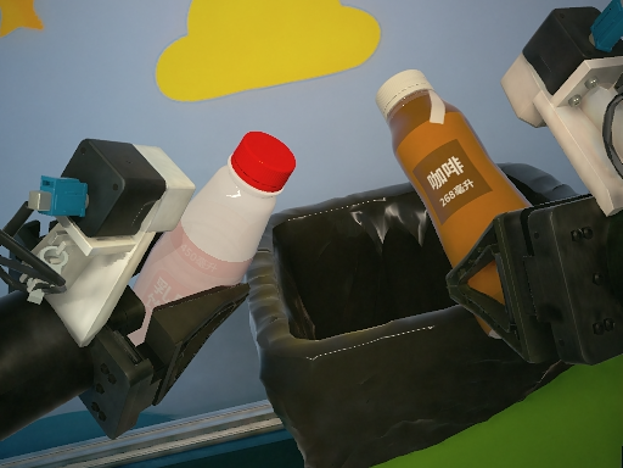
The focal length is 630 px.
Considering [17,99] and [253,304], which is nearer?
[253,304]

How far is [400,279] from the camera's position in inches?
27.27

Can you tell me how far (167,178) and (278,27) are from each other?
1.574ft

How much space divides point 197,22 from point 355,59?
7.10 inches

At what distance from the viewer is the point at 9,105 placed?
2.321ft

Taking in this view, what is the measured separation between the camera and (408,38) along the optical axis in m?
0.721

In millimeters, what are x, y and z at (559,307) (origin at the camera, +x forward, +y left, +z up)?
(255, -100, -30)

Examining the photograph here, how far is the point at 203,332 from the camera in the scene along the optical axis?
0.357m

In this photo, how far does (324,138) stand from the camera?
2.466ft

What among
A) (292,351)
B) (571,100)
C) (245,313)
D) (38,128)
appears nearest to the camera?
(571,100)

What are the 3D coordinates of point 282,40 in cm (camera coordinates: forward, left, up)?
(70.5, 3.2, 21.5)

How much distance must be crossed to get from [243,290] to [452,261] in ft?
0.389

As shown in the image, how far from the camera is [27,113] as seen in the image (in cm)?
71.2

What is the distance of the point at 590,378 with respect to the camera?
473mm

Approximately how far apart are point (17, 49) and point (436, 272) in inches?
20.19

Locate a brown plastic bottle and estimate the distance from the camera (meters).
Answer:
(453, 152), 0.354 meters

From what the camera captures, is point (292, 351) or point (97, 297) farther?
point (292, 351)

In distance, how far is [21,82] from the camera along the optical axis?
0.698m
